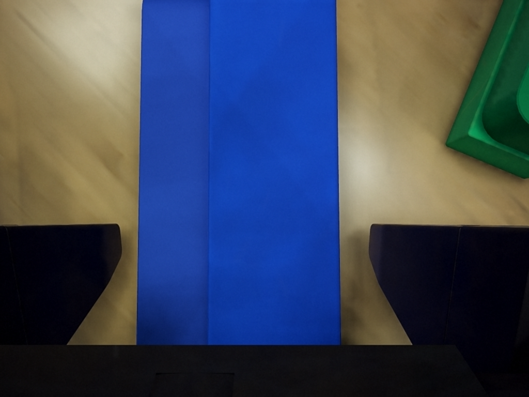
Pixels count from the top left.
planar end effector move to the point at x=108, y=64 (inches): 2.0 to the left, 2.0 up
planar end effector move to the point at x=13, y=47 (inches): 3.4 to the left, 2.2 up
planar end effector move to the point at x=496, y=43 (inches): 3.3 to the right, 2.3 up
the point at x=108, y=64 along-axis offset from the fingertips (inches): 1.7
